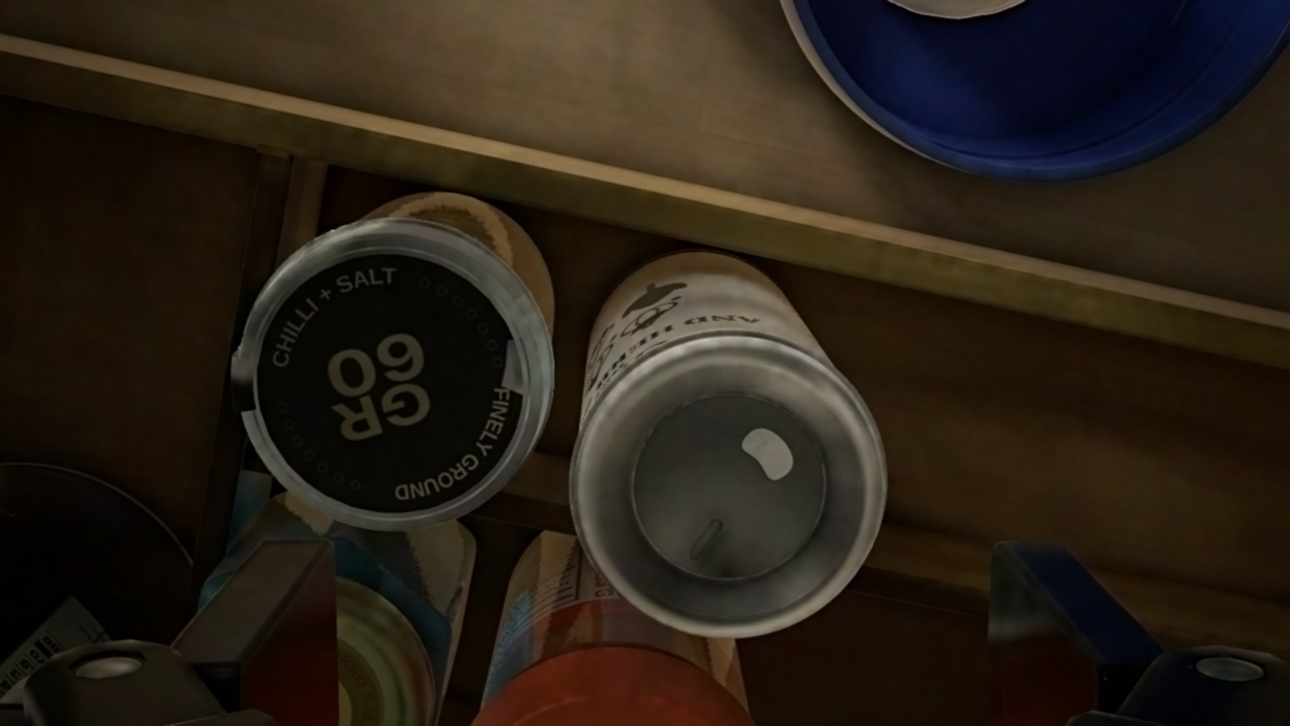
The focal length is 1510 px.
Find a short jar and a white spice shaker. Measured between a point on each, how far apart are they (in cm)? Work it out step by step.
Short jar: pixel (371, 412), depth ≈ 25.9 cm
White spice shaker: pixel (731, 534), depth ≈ 24.3 cm
Offset in the image plane ≈ 6.4 cm
Depth offset = 25.9 - 24.3 = 1.6 cm
Total distance = √(offset in the image plane² + depth offset²) = √(6.4² + 1.6²) = 6.6 cm
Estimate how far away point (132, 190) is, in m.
0.335
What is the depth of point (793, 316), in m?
0.287
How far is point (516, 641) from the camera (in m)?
0.284
